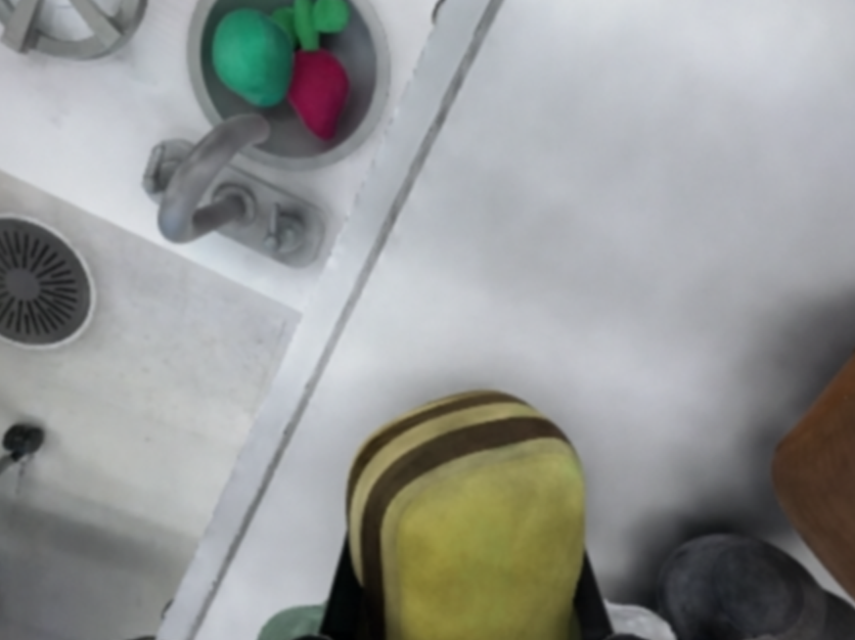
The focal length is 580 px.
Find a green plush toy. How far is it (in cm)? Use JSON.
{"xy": [256, 41], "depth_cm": 45.2}
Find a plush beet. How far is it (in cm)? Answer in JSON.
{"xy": [316, 82], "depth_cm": 48.7}
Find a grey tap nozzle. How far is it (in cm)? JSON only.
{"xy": [178, 211], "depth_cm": 35.6}
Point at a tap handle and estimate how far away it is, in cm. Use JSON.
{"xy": [285, 240], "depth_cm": 47.4}
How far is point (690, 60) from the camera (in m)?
0.126
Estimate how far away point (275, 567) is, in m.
0.174
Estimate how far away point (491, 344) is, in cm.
14.9
